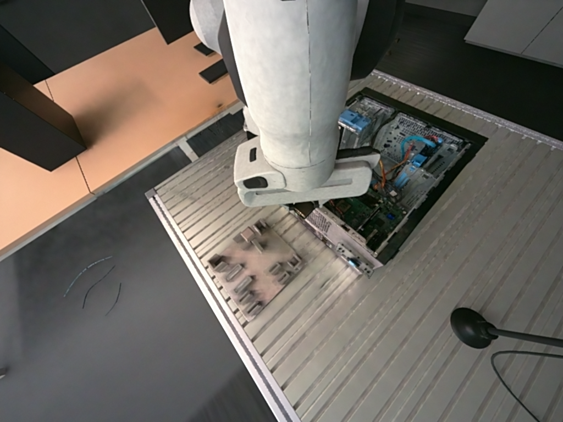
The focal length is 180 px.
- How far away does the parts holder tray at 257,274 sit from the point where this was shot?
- 20.5 inches
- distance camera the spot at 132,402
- 41.7 inches
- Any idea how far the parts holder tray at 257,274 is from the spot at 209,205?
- 12.2 inches
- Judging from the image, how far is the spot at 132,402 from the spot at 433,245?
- 69.5 inches
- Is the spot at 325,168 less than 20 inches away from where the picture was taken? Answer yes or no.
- yes
